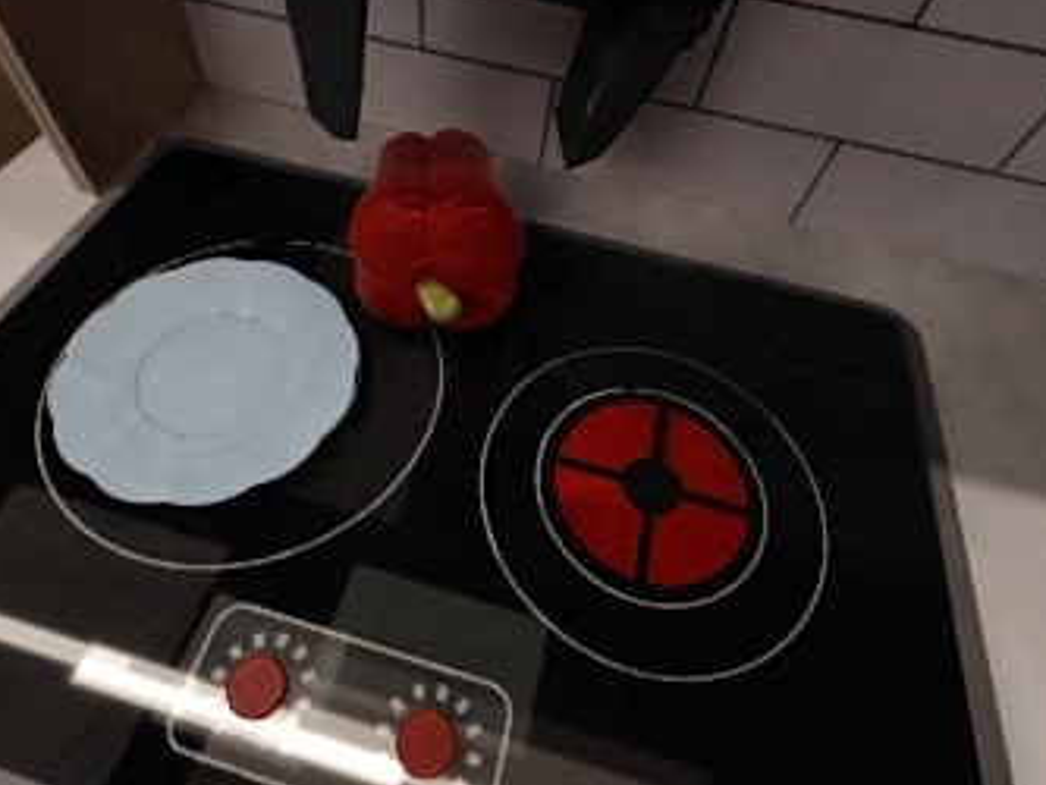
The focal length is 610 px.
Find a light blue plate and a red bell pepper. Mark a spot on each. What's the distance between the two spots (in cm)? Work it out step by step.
Light blue plate: pixel (230, 368), depth ≈ 16.9 cm
Red bell pepper: pixel (450, 208), depth ≈ 15.1 cm
Gap across the image ≈ 7.4 cm
Depth gap = 16.9 - 15.1 = 1.8 cm
Distance = √(gap across the image² + depth gap²) = √(7.4² + 1.8²) = 7.6 cm
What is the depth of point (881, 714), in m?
0.13
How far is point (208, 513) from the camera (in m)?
0.15
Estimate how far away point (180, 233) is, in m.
0.20
